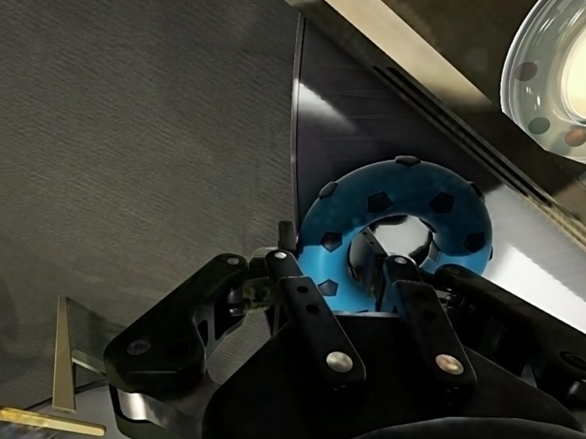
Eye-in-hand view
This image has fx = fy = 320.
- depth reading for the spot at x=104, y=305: 5.0 ft.
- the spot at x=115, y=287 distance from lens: 4.9 ft.
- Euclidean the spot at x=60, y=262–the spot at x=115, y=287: 0.9 ft.
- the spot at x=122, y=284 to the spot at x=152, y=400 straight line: 5.3 ft.
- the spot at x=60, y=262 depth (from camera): 4.6 ft.
